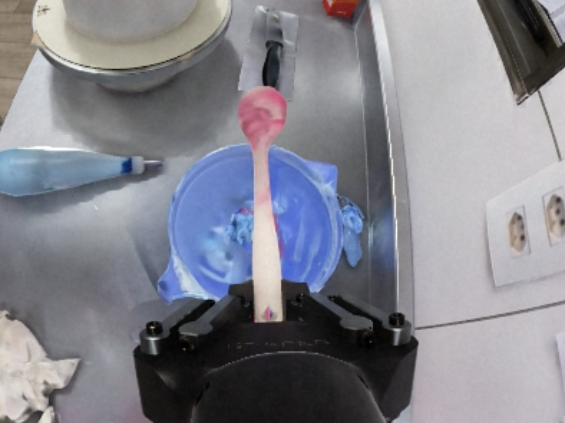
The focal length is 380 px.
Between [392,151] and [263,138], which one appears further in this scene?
[392,151]

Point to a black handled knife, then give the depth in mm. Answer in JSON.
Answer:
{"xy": [270, 65], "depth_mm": 581}

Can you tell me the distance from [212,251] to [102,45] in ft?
0.984

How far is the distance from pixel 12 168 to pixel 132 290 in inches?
8.53

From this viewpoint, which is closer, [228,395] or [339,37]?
[228,395]

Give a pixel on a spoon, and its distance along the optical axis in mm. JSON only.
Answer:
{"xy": [261, 129], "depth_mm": 284}

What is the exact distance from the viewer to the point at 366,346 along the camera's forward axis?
0.115m

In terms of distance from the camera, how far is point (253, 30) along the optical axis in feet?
2.069

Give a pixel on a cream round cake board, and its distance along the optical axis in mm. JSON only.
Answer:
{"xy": [212, 15], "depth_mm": 468}

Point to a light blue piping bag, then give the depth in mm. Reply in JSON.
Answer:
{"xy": [26, 165], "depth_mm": 394}

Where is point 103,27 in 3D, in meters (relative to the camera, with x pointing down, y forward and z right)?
(-0.221, 0.390, -0.215)

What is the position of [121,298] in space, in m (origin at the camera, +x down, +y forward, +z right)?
(0.109, 0.434, -0.198)

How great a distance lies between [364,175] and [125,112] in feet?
1.239

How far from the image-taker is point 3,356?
1.119ft

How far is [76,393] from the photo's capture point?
379 millimetres

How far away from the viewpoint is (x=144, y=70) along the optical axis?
41.7cm

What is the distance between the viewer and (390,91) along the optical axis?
22.08 inches

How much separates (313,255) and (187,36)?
32.4 cm

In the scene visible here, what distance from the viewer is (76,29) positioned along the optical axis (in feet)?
1.335

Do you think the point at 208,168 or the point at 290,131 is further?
the point at 290,131

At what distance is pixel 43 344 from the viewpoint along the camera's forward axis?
0.387m

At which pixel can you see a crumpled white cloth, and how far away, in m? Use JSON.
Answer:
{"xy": [6, 376], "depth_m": 0.336}
